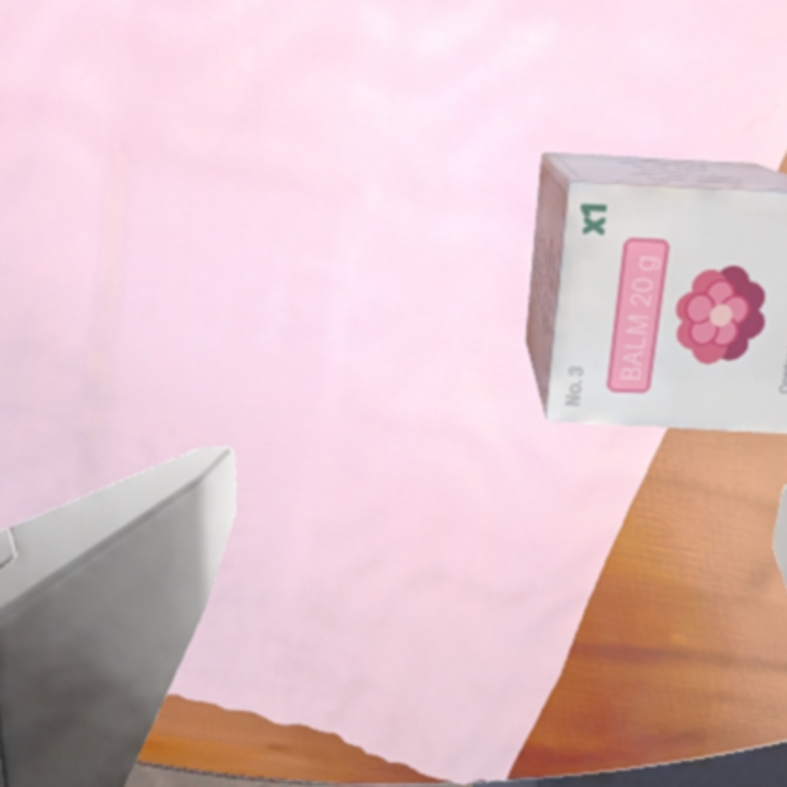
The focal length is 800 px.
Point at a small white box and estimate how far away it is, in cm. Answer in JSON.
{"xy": [713, 248], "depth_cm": 13.3}
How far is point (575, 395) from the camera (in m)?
0.141
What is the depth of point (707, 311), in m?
0.136
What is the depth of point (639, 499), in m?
0.197
